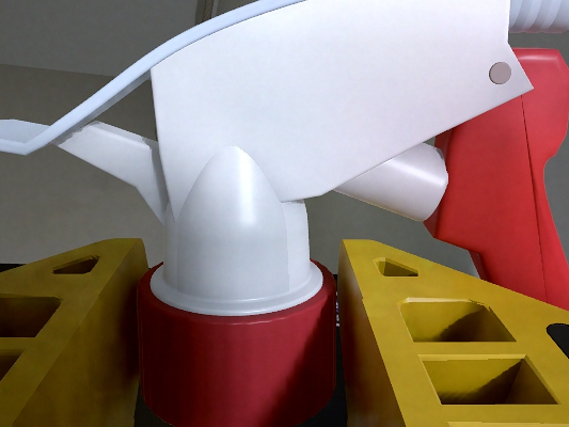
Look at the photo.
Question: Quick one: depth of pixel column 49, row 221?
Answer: 1.690 meters

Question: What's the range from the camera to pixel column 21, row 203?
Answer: 1.717 meters

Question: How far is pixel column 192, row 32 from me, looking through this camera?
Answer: 0.078 meters

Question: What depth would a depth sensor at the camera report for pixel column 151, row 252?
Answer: 1.690 meters

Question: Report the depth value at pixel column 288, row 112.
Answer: 0.081 meters

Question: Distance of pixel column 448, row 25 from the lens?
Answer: 0.078 meters

